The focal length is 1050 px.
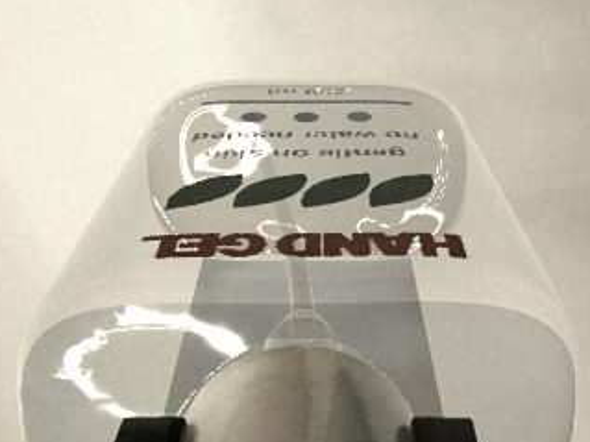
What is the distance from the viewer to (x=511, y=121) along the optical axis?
32.8 centimetres

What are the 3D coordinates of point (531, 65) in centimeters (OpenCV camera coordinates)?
(7.4, -4.8, 32.0)

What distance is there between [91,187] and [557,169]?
5.94 inches

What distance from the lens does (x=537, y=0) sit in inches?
12.31

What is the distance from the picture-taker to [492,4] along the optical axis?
314 mm

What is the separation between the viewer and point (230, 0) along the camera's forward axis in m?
0.318

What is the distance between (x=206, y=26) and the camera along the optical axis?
1.053 feet

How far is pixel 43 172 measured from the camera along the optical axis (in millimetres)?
342

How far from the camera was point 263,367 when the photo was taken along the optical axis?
0.386 ft

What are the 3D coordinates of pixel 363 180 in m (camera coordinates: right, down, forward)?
(0.010, -0.006, 0.157)

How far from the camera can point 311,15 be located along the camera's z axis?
318 millimetres

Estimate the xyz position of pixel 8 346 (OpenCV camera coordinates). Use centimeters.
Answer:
(-9.8, 4.3, 36.7)

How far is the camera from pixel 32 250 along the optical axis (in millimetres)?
353
